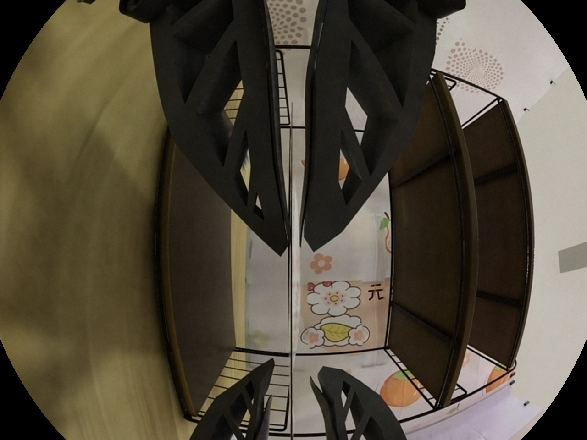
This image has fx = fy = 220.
The spot at pixel (176, 278) lies at roughly 168 mm from the camera.
From the camera's viewpoint, the closer of the spot at pixel (444, 395) and the spot at pixel (418, 198) is the spot at pixel (444, 395).
The picture puts the rack located at (456, 172) at a depth of 166 mm.
Relative to the camera, the spot at pixel (169, 316) sits at a depth of 154 mm.
